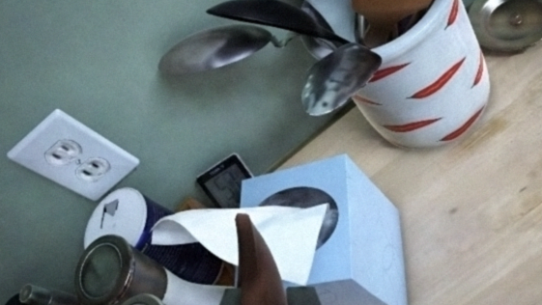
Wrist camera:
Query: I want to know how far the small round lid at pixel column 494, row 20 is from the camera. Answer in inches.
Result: about 23.6 inches
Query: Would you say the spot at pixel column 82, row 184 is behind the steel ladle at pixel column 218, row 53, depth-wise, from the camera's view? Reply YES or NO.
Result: YES
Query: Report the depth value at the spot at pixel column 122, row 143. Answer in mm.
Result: about 566 millimeters
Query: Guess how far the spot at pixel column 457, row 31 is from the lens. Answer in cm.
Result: about 46.3 centimeters
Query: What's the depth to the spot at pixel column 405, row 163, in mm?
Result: about 582 millimeters
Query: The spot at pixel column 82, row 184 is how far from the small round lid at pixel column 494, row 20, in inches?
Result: about 19.2 inches
